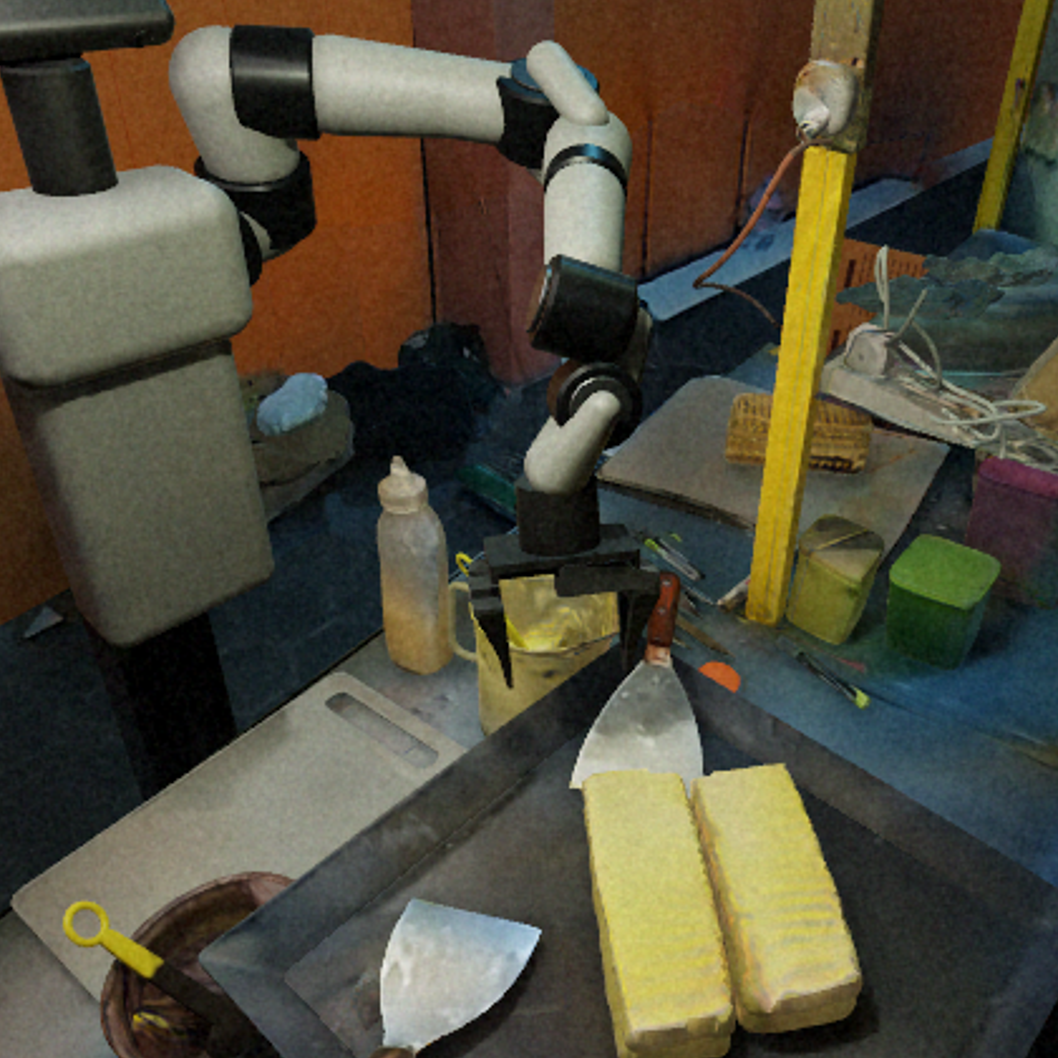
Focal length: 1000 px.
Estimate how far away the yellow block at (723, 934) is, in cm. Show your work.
Real span ~ 15.8 cm
Edges: (694, 778), (741, 1025)
Apparent span = sqrt((741 - 694)**2 + (1025 - 778)**2) = 251 px
Distance from the camera = focal length * real span / apparent span = 1000 * 15.8 / 251 = 62.9 cm
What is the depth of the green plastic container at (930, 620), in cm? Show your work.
Real span ~ 10.3 cm
Edges: (886, 622), (979, 629)
Apparent span = sqrt((979 - 886)**2 + (629 - 622)**2) = 93 px
Distance from the camera = focal length * real span / apparent span = 1000 * 10.3 / 93 = 110.8 cm
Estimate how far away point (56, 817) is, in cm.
184.3
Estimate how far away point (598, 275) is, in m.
0.64
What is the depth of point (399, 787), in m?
0.89
